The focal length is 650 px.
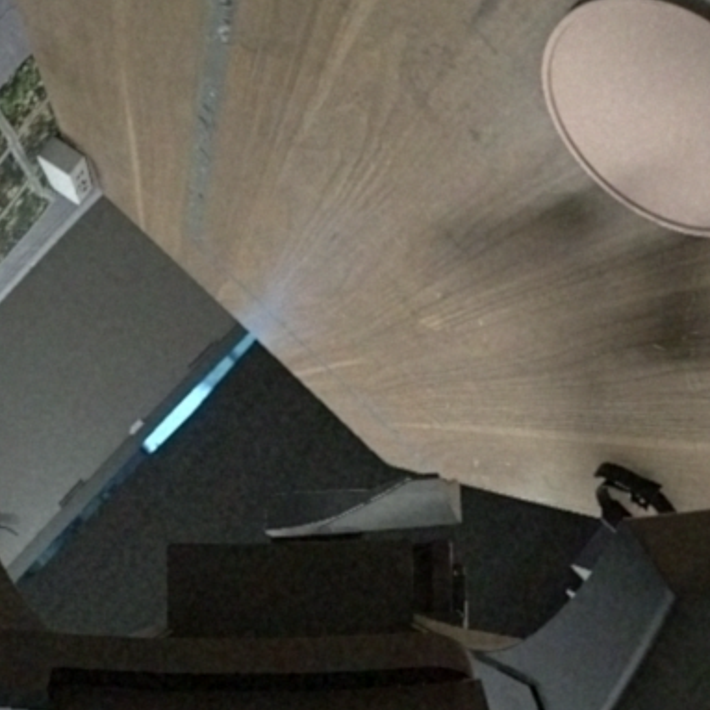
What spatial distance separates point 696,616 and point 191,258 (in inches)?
36.11

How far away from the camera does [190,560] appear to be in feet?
0.42

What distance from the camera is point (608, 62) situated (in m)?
0.19

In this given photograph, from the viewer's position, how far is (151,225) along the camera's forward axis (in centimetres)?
92.7

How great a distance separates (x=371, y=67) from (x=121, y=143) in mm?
489

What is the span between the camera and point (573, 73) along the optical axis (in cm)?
20.6

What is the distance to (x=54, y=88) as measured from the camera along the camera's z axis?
67.9 centimetres

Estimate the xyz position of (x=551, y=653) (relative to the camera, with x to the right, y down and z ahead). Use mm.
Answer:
(24, 34, 68)

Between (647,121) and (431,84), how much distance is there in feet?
0.34

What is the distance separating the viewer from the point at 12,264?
992mm

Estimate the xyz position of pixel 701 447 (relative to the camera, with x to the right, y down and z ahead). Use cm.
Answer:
(19.7, 4.9, 33.3)

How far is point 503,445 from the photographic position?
23.08 inches

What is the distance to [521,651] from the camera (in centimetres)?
7.6

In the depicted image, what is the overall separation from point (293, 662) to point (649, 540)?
0.03 m

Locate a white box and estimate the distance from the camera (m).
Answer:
(65, 180), 0.870 m
